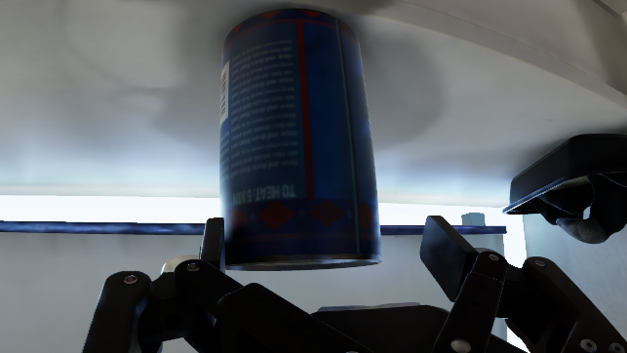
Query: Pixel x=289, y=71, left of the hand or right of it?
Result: Left
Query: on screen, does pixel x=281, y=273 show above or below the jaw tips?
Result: Below
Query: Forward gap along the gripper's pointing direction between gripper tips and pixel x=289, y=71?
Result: 0.7 centimeters
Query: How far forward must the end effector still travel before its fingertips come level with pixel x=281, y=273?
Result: 28.4 centimeters
